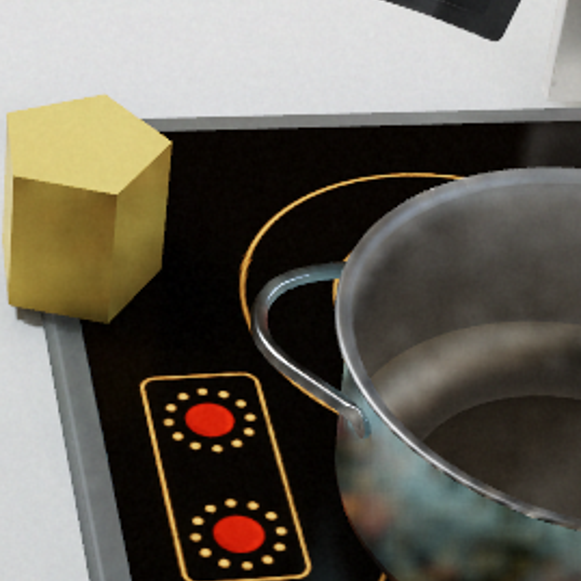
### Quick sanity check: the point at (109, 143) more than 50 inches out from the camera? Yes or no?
No

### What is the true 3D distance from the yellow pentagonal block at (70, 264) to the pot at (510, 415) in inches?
4.4 inches

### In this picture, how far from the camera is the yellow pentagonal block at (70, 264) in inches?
22.7 inches

